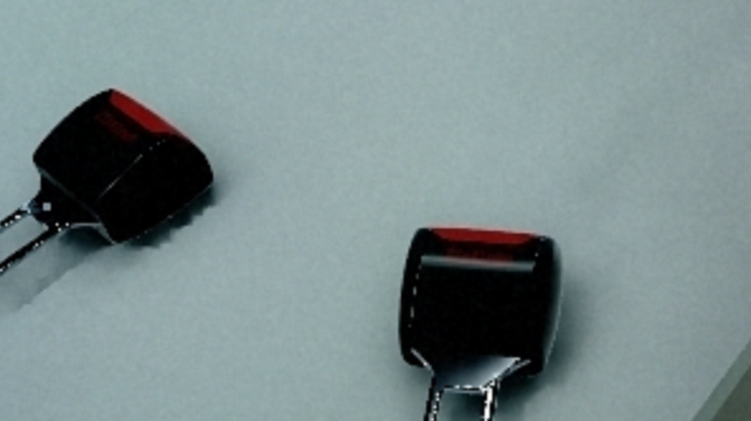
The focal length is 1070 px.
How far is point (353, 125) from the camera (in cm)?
43.2
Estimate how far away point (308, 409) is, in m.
0.345
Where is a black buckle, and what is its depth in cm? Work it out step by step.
Pixel: (460, 315)
Edges: (398, 344), (547, 359)
Size in pixels = sqrt((547 - 398)^2 + (359 - 344)^2) = 150 px
Real size: about 4.8 cm
Distance from the camera = focal length * real size / size in pixels = 1070 * 4.8 / 150 = 34.2 cm
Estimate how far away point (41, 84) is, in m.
0.455
